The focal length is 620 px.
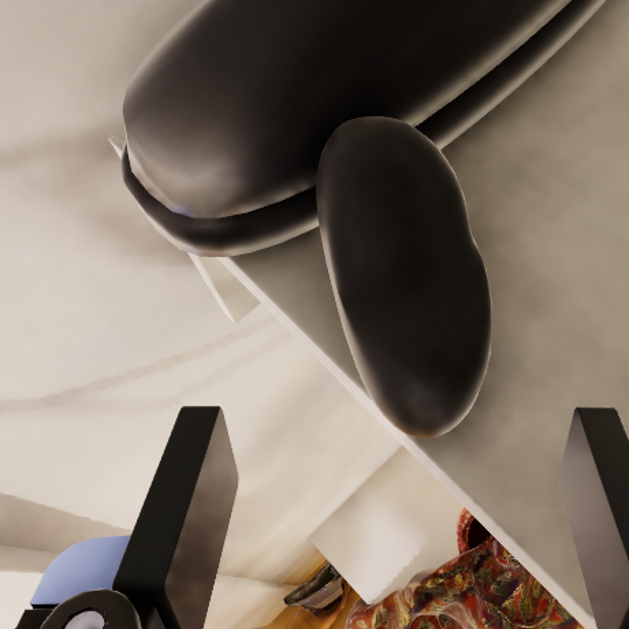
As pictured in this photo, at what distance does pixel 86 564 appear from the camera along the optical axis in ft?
0.297

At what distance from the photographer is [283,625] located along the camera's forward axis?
4.786 feet

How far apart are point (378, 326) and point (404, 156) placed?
0.044 m

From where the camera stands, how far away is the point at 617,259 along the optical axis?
8.05 inches

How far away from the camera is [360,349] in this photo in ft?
0.520

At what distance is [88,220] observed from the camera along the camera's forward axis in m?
0.272

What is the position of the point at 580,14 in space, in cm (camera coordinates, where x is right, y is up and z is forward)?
(10.3, 11.5, 23.7)

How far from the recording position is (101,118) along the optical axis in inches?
9.63

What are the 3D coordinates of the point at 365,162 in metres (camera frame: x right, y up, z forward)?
(0.014, 0.039, 0.162)

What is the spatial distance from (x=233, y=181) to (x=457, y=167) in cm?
8.4

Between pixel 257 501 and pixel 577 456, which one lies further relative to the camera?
pixel 257 501

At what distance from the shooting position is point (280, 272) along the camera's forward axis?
21.8cm

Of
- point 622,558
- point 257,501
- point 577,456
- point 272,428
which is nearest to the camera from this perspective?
point 622,558

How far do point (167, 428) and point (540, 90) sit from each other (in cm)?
32.7

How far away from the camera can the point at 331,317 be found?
8.19 inches

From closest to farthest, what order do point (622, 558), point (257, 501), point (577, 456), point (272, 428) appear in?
point (622, 558)
point (577, 456)
point (272, 428)
point (257, 501)

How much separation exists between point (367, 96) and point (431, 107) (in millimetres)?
28

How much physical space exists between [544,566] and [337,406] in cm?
53.0

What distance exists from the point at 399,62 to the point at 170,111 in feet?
0.237

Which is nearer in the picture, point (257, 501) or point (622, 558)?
point (622, 558)

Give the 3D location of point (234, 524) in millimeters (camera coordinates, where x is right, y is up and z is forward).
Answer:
(-92, -247, 726)

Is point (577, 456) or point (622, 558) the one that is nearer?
point (622, 558)

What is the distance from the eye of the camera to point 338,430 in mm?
765
